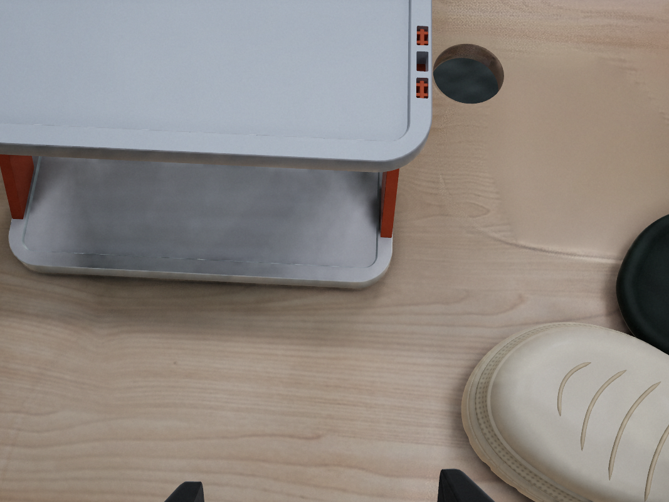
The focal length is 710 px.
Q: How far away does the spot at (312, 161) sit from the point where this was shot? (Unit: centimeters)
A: 29 centimetres
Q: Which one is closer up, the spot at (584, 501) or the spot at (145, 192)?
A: The spot at (584, 501)
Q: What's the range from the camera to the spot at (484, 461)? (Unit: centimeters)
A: 40 centimetres
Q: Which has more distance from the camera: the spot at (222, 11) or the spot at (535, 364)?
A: The spot at (535, 364)
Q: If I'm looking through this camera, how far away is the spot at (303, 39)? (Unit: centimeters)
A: 31 centimetres
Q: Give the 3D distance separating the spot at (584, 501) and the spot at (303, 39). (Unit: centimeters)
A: 27 centimetres
